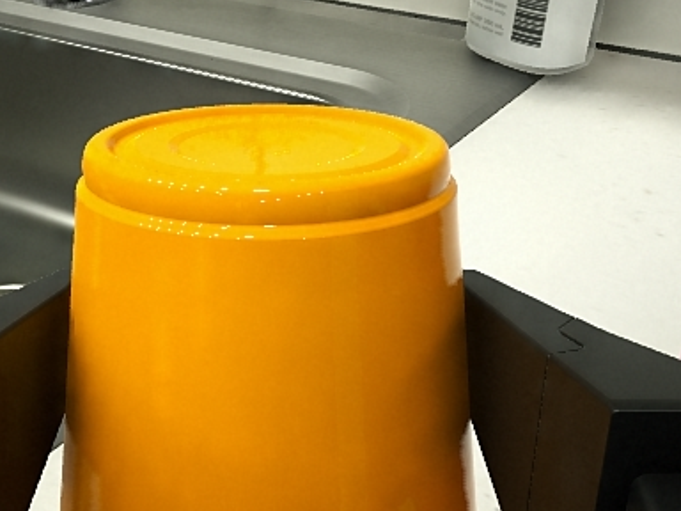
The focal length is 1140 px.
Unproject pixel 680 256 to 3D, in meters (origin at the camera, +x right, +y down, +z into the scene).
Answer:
(0.128, 0.000, 0.436)

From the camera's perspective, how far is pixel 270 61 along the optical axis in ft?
2.063

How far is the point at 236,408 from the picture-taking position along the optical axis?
0.157m

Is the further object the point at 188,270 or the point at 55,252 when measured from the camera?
the point at 55,252

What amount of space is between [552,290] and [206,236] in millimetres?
280

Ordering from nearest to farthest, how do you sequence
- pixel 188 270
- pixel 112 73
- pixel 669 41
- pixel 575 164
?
pixel 188 270 < pixel 575 164 < pixel 669 41 < pixel 112 73

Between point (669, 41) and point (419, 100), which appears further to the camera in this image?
point (669, 41)

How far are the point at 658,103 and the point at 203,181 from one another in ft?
1.498

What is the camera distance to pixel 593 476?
0.440ft

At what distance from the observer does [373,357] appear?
6.30 inches

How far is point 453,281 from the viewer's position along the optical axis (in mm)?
172

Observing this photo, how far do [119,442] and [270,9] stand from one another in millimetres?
564

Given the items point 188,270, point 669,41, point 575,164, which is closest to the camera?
point 188,270

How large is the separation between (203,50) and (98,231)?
1.651ft

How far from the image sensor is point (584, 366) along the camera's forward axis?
5.56 inches

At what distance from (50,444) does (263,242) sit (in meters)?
0.054

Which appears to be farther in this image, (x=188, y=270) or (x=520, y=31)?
(x=520, y=31)

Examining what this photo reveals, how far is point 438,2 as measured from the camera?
2.234ft

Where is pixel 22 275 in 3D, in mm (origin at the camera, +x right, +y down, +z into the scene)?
(-192, 12, 682)

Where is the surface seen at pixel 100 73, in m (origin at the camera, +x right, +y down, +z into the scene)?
(-0.144, -0.109, 0.673)

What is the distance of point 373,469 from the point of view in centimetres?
16.4

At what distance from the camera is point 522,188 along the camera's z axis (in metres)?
0.487

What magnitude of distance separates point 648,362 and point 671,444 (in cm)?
1.6
